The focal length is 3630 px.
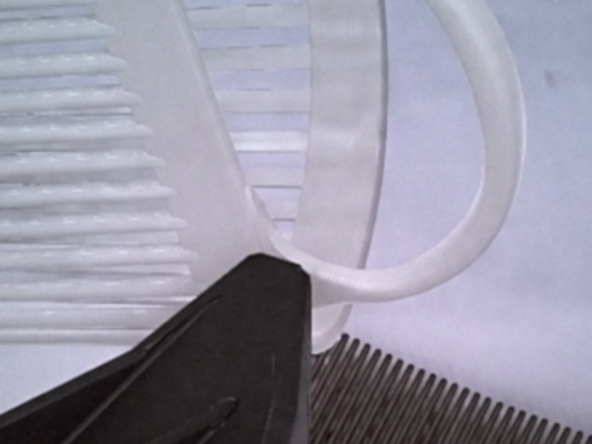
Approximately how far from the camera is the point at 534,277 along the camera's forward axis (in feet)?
2.62

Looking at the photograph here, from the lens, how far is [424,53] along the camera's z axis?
2.687 feet

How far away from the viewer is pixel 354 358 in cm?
79.0

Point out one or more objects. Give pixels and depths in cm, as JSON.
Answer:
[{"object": "dark comb", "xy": [360, 438], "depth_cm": 77.5}, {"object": "white plastic basket", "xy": [172, 190], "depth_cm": 55.3}]

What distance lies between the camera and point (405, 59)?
818 millimetres

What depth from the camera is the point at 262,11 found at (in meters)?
0.63

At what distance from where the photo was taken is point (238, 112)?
0.63 meters

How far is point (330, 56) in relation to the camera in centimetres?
62.4

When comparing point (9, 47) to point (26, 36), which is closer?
point (26, 36)

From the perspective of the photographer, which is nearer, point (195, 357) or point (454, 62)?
point (195, 357)

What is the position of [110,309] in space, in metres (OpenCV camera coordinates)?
(-0.029, 0.014, 0.576)

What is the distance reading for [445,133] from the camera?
811 millimetres

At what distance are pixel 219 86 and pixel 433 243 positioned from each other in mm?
61

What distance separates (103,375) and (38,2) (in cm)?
5.6

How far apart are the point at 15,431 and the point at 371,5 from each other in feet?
0.42

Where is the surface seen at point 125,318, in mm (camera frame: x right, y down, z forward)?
(-27, 15, 575)

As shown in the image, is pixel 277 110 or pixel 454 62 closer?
pixel 277 110

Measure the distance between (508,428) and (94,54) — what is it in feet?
0.88
